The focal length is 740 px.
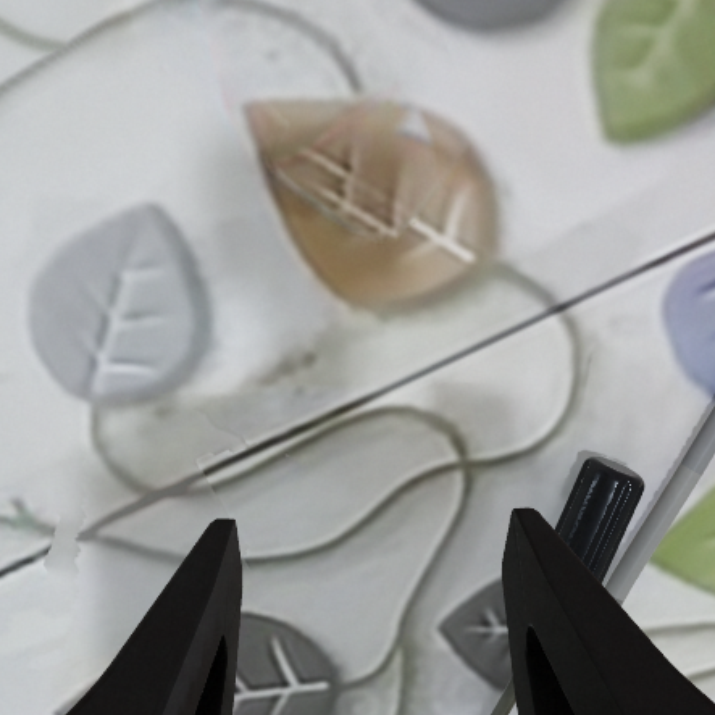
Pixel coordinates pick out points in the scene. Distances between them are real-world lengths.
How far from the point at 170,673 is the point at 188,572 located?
0.02m

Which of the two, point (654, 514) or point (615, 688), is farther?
point (654, 514)

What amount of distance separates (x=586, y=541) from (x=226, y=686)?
0.10 m

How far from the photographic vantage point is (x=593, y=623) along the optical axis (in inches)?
2.99

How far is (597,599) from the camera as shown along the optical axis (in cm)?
8.0

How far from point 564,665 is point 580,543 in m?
0.09

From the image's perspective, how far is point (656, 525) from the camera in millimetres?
172

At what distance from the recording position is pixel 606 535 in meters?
0.16

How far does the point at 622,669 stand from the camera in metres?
0.07

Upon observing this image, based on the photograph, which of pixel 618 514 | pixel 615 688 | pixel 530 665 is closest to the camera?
pixel 615 688

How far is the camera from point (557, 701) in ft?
0.30

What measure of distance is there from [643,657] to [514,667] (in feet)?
0.11

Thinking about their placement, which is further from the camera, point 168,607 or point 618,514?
point 618,514

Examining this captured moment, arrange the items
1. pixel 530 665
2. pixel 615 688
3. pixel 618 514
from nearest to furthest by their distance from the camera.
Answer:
pixel 615 688 < pixel 530 665 < pixel 618 514

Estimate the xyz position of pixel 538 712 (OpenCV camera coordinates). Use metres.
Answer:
(0.022, 0.043, 0.091)

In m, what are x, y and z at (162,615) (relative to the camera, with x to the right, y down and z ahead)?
(-0.021, 0.028, 0.081)

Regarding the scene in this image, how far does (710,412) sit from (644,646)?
0.11 m

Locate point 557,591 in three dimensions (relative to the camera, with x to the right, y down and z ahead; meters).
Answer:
(0.022, 0.026, 0.081)

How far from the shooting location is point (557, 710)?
0.09 m

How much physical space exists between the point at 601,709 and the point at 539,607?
0.02 m

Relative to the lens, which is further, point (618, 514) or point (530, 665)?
point (618, 514)

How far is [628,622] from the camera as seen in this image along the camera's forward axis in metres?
0.08

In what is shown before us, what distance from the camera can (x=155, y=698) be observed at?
2.71 inches
